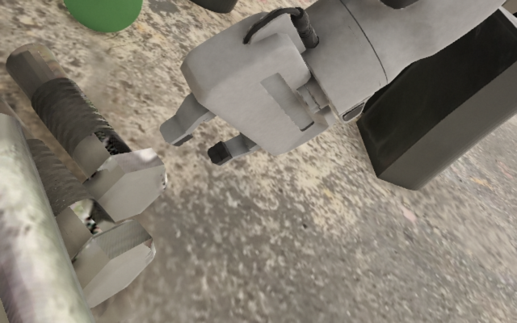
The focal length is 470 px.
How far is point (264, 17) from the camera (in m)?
0.30
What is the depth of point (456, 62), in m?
0.71
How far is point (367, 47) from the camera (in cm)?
34.2
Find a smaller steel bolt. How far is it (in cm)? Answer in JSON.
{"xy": [140, 184], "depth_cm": 40.6}
